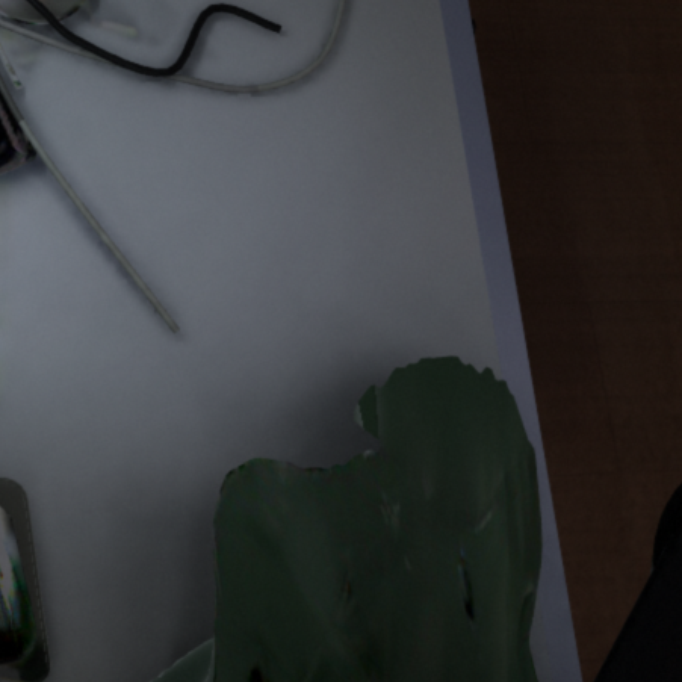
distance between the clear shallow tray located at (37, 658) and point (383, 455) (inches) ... 8.9
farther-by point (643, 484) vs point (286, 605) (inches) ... 42.0
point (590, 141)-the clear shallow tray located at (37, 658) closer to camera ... clear shallow tray located at (37, 658)
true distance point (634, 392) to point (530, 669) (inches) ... 40.7
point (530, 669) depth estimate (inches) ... 42.5
